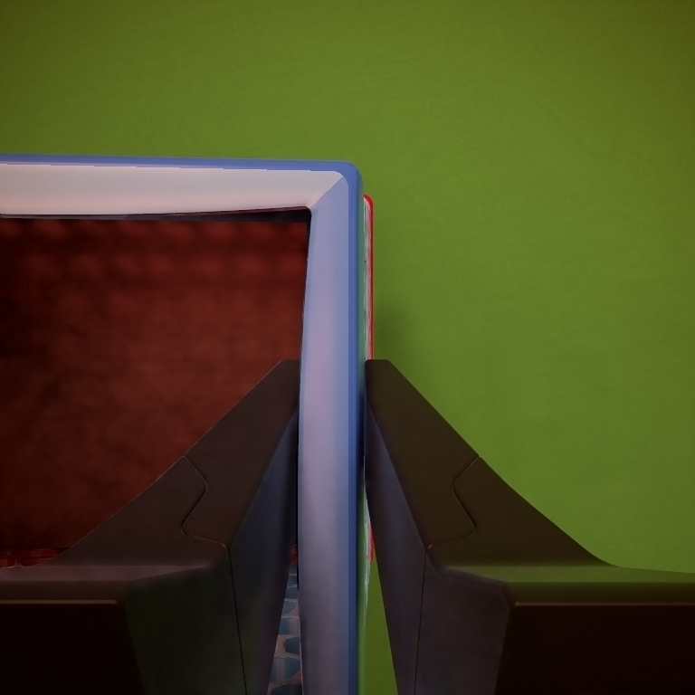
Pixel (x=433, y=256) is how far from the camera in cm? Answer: About 29.7 cm
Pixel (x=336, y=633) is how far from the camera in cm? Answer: About 9.6 cm
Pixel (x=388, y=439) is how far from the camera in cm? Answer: About 8.9 cm
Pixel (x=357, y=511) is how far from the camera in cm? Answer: About 9.8 cm
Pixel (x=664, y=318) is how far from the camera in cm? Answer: About 28.2 cm
